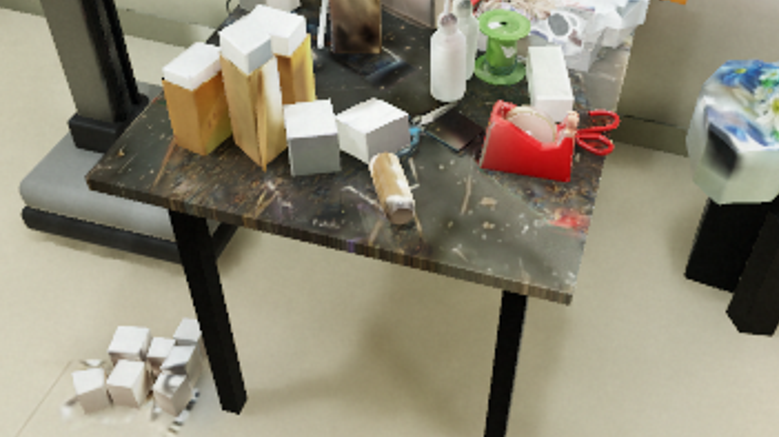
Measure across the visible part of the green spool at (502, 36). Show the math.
Actual size ≈ 13.4 cm
Edge pixels: (498, 84), (505, 8)
Apparent size = sqrt((505 - 498)^2 + (84 - 8)^2) = 76 px
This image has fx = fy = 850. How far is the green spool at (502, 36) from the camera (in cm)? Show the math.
Depth = focal length * actual size / apparent size = 850 * 13.4 / 76 = 149.9 cm
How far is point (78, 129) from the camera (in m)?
2.028
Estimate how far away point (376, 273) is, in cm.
213.1
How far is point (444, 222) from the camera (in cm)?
128.1
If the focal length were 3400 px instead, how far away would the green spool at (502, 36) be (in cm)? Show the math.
Depth = focal length * actual size / apparent size = 3400 * 13.4 / 76 = 599.5 cm
